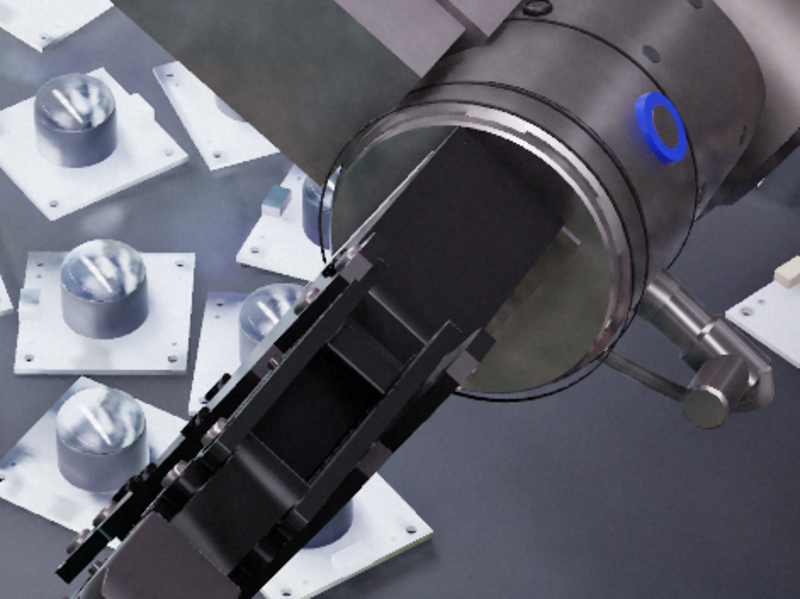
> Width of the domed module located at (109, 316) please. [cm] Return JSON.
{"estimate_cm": 4.2}
